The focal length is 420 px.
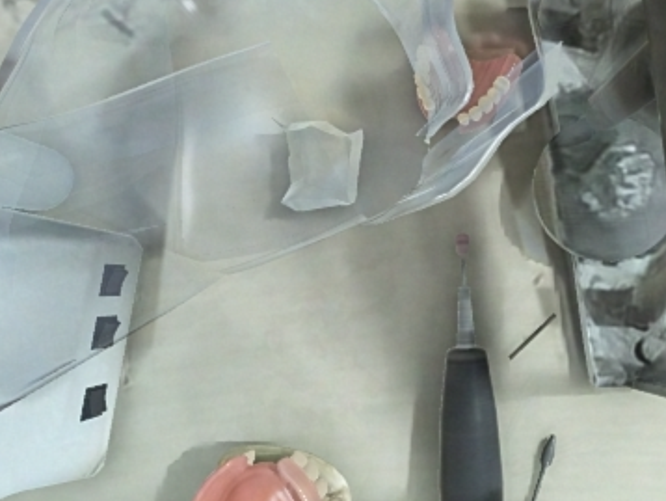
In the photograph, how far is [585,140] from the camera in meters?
0.174

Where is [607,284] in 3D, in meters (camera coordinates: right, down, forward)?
(0.132, 0.016, 0.171)

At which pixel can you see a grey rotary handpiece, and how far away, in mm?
[473,451], 174 mm

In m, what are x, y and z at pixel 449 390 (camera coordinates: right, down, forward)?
(0.056, 0.064, 0.186)

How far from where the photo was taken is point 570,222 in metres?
0.173

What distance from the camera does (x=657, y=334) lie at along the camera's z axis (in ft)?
0.524

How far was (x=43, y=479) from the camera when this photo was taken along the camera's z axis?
0.766 feet

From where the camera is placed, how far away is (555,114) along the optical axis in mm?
189

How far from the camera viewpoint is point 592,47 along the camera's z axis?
180 millimetres

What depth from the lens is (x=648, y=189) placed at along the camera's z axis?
16.1 cm

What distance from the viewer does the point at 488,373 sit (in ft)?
0.603
